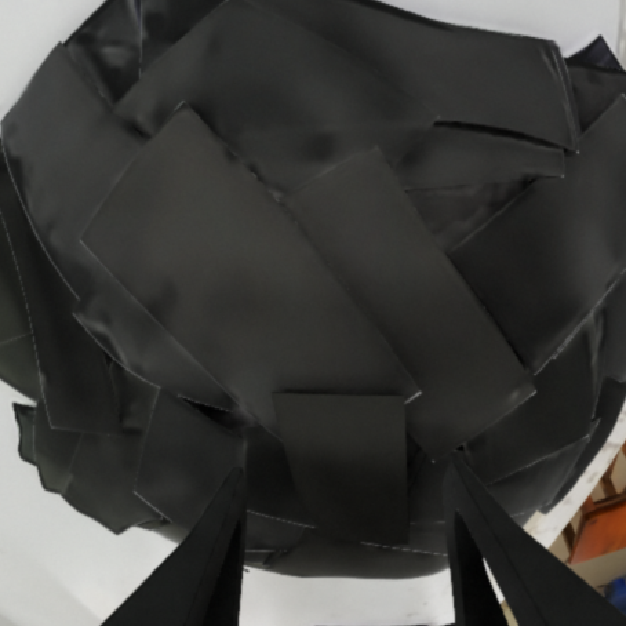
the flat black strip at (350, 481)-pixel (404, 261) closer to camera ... Pixel (404, 261)
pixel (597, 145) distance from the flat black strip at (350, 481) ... 15.3 centimetres
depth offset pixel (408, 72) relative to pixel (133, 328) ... -4.6 centimetres
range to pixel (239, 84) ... 11.6 centimetres
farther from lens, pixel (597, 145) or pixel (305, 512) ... Pixel (305, 512)
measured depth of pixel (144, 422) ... 19.6 centimetres
